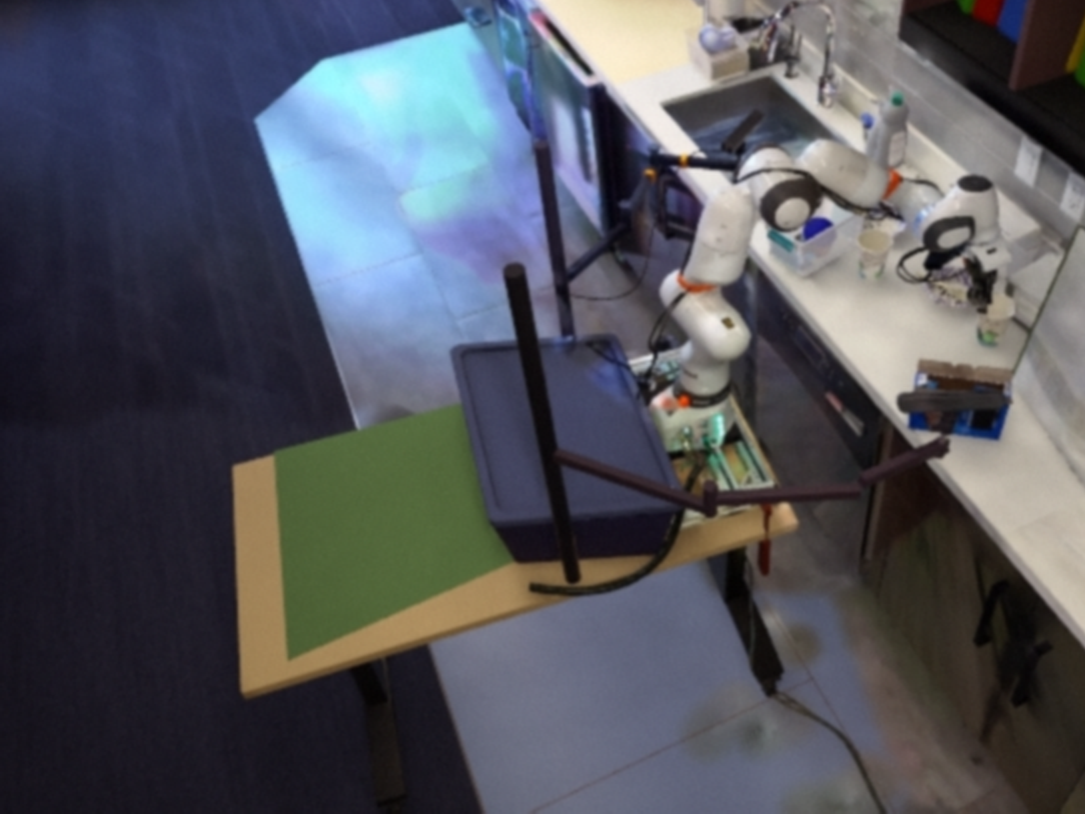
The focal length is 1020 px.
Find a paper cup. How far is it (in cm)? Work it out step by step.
Pixel: (992, 321)
Edge pixels: (980, 345), (1004, 296)
Span in the image = √((1004 − 980)² + (345 − 296)²) = 55 px
Physical span ≈ 12.8 cm
Depth = focal length × physical span ÷ span in the image = 1020 × 12.8 ÷ 55 = 237.4 cm
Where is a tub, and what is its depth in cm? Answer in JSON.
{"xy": [632, 539], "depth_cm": 212.7}
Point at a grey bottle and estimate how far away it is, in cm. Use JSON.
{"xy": [892, 129], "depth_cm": 286.2}
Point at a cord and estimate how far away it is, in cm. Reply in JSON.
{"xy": [576, 591], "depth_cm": 211.9}
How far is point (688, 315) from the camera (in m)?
2.118
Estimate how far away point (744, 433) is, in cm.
237.7
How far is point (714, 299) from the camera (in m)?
2.117
